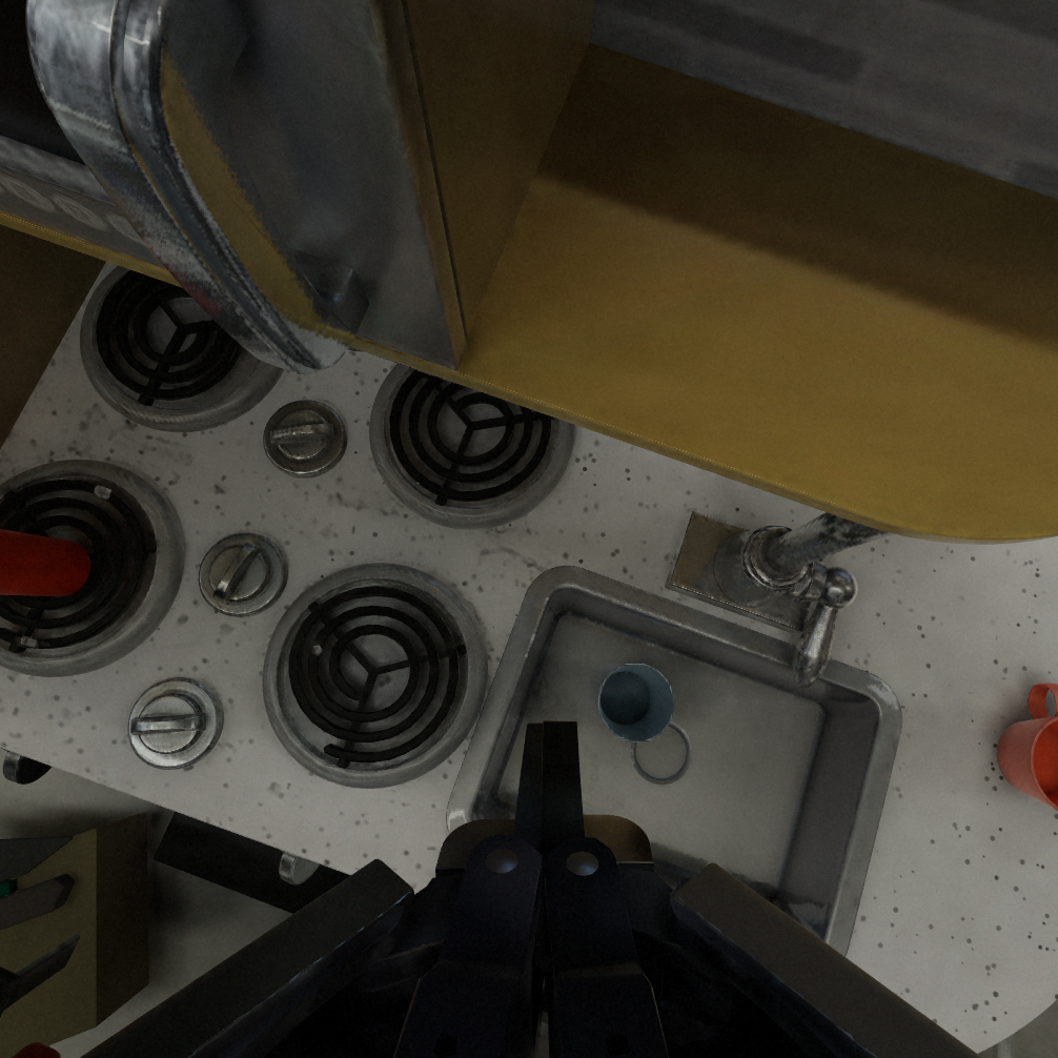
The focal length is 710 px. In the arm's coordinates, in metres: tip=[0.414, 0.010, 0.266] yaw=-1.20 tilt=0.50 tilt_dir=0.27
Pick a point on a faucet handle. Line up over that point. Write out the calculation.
Faucet handle: pixel (832, 586)
Going straight down, the gripper lands at: (535, 698)
Offset right in the picture: about 0.171 m
Offset up in the picture: about 0.067 m
Picture right, in the arm's axes = (cos(yaw), sin(yaw)) = (cos(-1.20), sin(-1.20)) = (0.362, -0.932)
Picture up, in the arm's axes = (-sin(yaw), cos(yaw)) = (0.932, 0.362)
Move = offset right * picture right + offset up * picture up = 0.171 * (0.362, -0.932) + 0.067 * (0.932, 0.362) = (0.124, -0.135) m
Goal = tip + move = (0.414, 0.010) + (0.124, -0.135) = (0.538, -0.125) m
Length of the move = sqrt(0.124^2 + (-0.135)^2) = 0.183 m
Lined up before the move (within 0.02 m)? 0.183 >= 0.02, so no
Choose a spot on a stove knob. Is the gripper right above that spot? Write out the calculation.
Stove knob: pixel (308, 435)
Going straight down, the gripper lands at: (535, 698)
Offset right in the picture: about -0.146 m
Offset up in the picture: about 0.166 m
Picture right, in the arm's axes = (cos(yaw), sin(yaw)) = (cos(-1.20), sin(-1.20)) = (0.362, -0.932)
Picture up, in the arm's axes = (-sin(yaw), cos(yaw)) = (0.932, 0.362)
Move = offset right * picture right + offset up * picture up = -0.146 * (0.362, -0.932) + 0.166 * (0.932, 0.362) = (0.102, 0.196) m
Goal = tip + move = (0.414, 0.010) + (0.102, 0.196) = (0.516, 0.206) m
Length of the move = sqrt(0.102^2 + 0.196^2) = 0.221 m
Lined up (within 0.02 m)? 0.221 >= 0.02, so no
